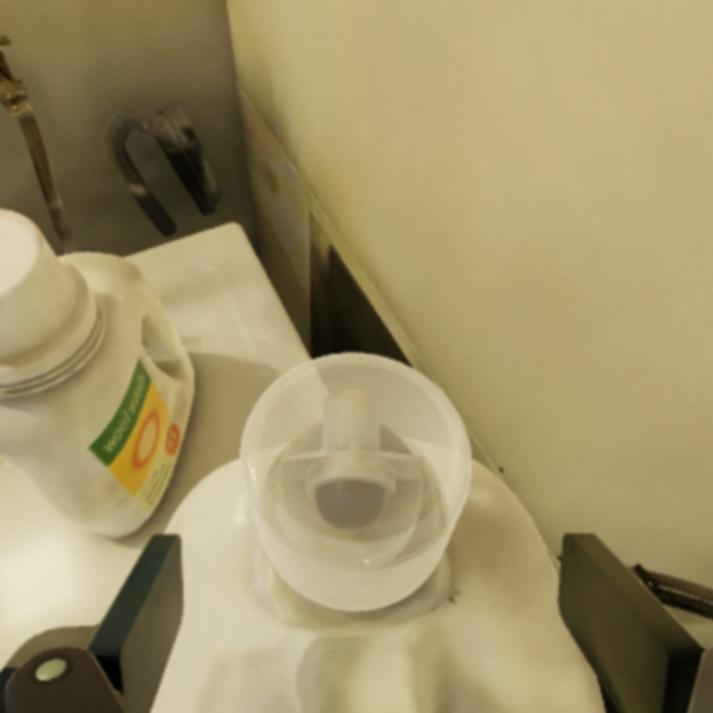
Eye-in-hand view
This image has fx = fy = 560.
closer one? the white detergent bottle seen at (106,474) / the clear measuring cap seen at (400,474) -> clear measuring cap
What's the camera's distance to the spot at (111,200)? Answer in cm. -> 75
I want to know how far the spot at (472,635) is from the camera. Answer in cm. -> 18
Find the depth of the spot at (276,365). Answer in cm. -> 46
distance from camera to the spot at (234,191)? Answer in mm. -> 852
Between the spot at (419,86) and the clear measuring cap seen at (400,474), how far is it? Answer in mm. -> 293
